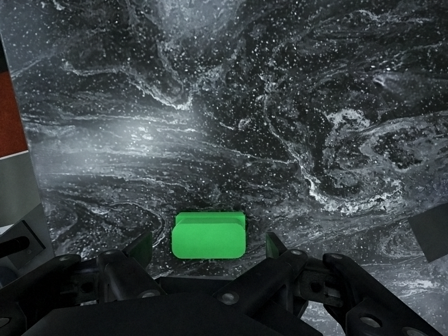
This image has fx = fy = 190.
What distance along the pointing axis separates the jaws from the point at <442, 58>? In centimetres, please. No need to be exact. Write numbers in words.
four centimetres

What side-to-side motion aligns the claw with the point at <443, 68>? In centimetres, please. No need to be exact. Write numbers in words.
twenty-four centimetres right

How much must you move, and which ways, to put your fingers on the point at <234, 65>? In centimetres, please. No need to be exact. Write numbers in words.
two centimetres right, seventeen centimetres up and three centimetres forward

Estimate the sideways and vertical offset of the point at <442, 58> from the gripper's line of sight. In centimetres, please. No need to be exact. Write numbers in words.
twenty-four centimetres right and seventeen centimetres up

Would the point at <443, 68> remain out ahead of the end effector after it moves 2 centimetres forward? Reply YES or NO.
YES

